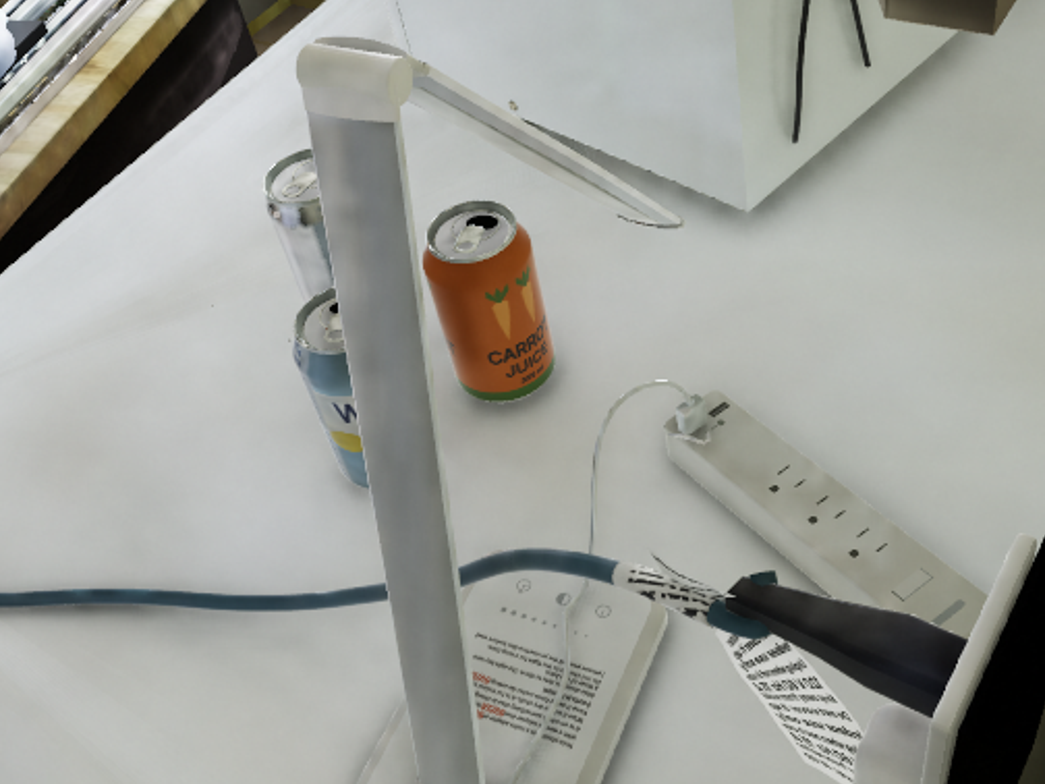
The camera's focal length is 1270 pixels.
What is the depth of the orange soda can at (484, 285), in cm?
78.8
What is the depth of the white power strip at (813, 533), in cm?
67.0
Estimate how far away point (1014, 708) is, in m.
0.330
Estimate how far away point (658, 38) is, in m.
0.817
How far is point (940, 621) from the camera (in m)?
0.603
